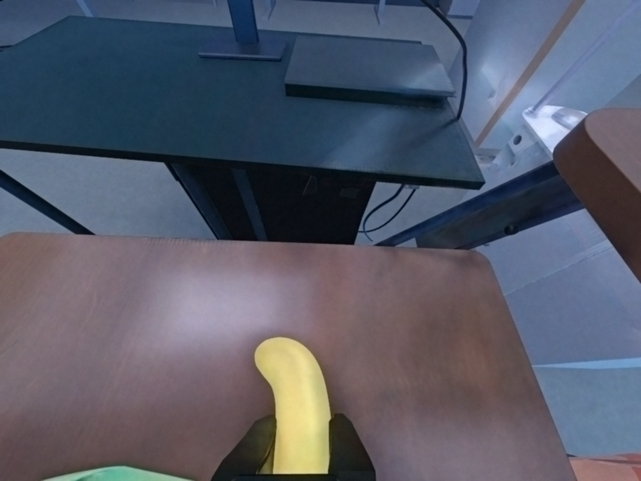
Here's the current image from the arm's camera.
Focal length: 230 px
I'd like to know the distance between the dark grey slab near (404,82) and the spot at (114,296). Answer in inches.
23.7 inches
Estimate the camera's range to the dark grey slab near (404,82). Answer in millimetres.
493 millimetres
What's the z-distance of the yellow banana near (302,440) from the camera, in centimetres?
10.1 centimetres
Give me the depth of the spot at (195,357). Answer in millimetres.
159 millimetres
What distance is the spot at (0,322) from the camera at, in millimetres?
167 millimetres
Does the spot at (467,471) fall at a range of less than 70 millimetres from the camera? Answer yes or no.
No
